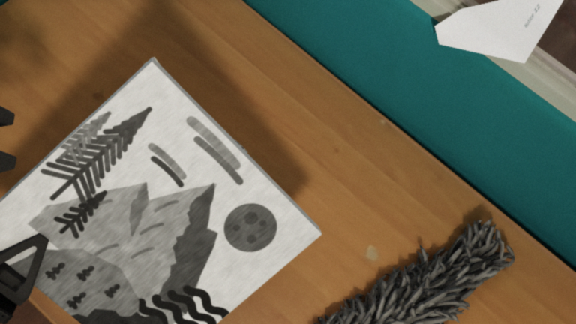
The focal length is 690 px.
> Depth reading at the spot at pixel <373, 214>? Answer in a sentence.
Looking through the camera, the spot at pixel <373, 214> is about 108.7 centimetres away.
> What's the camera depth reading for the white paper sheet at <491, 25>? Answer in a sentence.
The distance from the camera to the white paper sheet at <491, 25> is 88.6 centimetres.
> Given the spot at pixel <154, 251> and the spot at pixel <328, 3>, return the one closer to the camera. Answer in a sentence.
Looking at the spot at pixel <154, 251> and the spot at pixel <328, 3>, the camera sits closer to the spot at pixel <154, 251>.
> The white paper sheet at <491, 25> and the spot at pixel <488, 181>: distance? Answer in a sentence.
The straight-line distance between the white paper sheet at <491, 25> and the spot at pixel <488, 181> is 33.2 centimetres.
